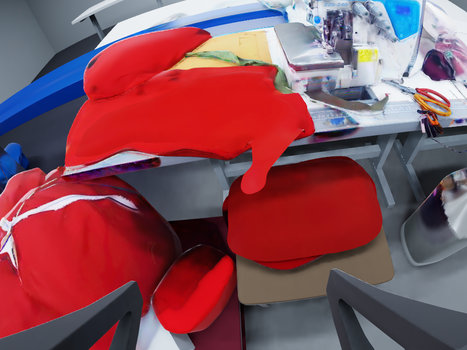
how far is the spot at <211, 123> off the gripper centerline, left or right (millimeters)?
Left by 38 mm
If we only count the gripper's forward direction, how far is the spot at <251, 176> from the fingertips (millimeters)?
298 mm
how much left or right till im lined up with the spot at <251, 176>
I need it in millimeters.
Right by 32 mm
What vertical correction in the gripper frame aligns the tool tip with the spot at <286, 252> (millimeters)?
Down by 240 mm
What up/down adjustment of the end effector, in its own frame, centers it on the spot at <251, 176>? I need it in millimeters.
Down by 42 mm
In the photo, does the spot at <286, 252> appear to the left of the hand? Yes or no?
No
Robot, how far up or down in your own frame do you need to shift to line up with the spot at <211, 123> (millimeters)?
Up by 34 mm
